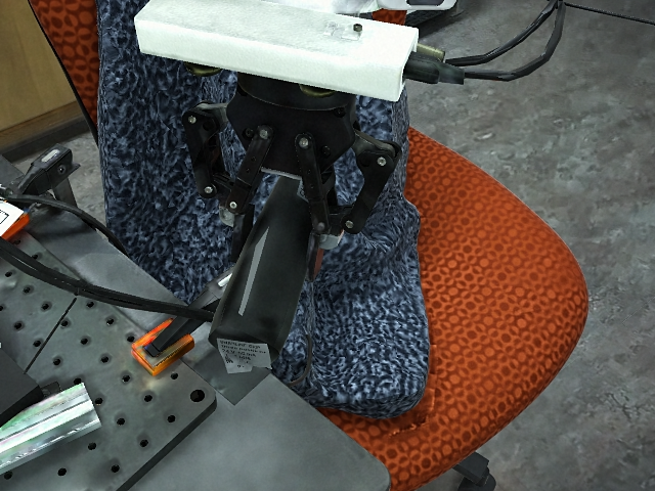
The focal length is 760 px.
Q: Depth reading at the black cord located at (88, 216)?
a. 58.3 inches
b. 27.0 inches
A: b. 27.0 inches
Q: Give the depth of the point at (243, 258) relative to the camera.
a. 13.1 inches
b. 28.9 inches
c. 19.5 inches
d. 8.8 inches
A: c. 19.5 inches
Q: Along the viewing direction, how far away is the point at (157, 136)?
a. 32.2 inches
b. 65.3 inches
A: a. 32.2 inches
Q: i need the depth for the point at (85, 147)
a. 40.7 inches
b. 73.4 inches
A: b. 73.4 inches
